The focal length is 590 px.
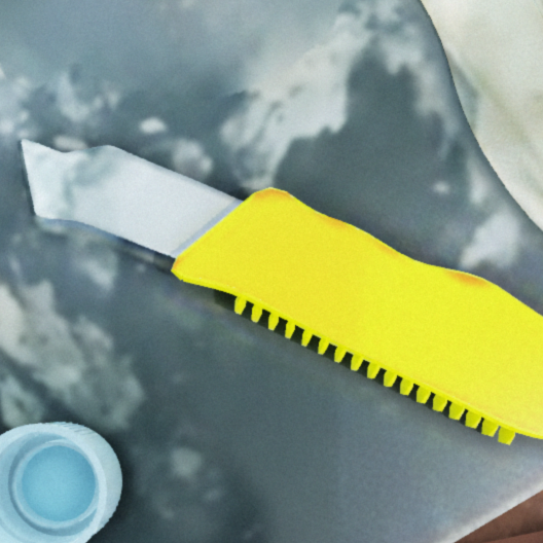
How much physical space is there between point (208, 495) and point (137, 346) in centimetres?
4.3

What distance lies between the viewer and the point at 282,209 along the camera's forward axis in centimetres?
14.6

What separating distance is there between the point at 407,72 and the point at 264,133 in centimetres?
4.1

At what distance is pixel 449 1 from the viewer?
0.167m

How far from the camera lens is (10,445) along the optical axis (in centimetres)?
13.8

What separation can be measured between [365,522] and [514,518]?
3.309ft

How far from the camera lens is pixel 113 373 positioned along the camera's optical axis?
15.2cm

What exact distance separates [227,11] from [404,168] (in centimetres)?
6.2

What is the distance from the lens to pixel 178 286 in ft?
0.512

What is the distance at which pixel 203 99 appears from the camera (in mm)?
165

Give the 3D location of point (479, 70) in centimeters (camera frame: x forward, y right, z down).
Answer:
(16.4, 5.5, -5.1)

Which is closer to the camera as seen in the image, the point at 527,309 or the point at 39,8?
the point at 527,309

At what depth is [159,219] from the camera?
153 millimetres

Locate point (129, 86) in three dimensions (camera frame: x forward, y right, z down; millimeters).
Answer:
(167, -37, -47)

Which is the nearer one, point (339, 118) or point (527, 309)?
point (527, 309)

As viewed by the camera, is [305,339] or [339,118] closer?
[305,339]

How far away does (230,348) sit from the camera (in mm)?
153
